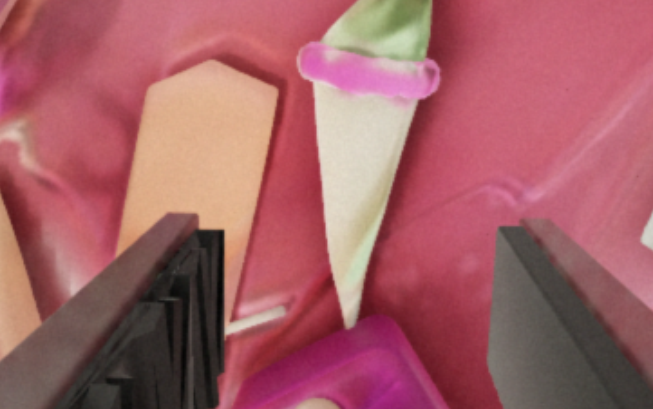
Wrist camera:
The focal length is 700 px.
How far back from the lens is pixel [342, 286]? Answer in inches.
It's roughly 8.5 in from the lens.

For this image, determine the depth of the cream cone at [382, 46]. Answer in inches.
Close to 7.3 in.

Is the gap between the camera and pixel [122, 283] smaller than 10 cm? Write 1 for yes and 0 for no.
1

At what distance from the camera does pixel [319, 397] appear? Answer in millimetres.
Around 197 mm.

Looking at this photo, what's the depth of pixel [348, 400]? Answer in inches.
Roughly 7.7 in from the viewpoint.

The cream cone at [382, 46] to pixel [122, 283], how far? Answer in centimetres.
~13.6 cm

